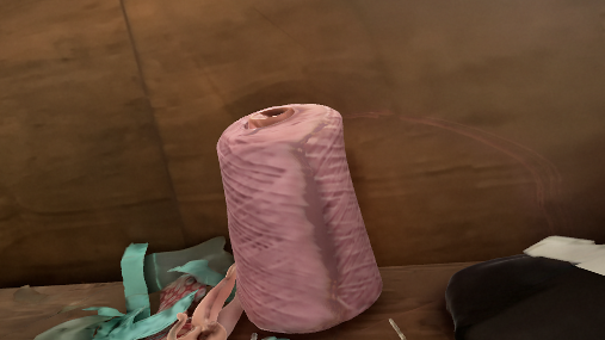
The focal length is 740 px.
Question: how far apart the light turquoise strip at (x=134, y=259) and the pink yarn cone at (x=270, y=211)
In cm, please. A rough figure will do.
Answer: Close to 25 centimeters.

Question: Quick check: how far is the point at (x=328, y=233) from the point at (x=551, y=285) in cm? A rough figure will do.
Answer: The distance is about 17 centimeters.

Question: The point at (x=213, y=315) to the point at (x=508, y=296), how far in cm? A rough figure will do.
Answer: Roughly 25 centimeters in a straight line.

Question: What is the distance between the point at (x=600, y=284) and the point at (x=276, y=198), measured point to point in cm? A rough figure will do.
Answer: The distance is about 25 centimeters.

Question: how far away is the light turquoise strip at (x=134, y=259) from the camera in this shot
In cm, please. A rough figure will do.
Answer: The light turquoise strip at (x=134, y=259) sits about 77 centimeters away.

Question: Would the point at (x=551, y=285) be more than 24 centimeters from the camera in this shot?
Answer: Yep.

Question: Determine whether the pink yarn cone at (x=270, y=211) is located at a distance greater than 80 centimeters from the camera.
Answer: Nope.

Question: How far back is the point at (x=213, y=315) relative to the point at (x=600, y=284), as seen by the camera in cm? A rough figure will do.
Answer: Depth difference is 8 centimeters.

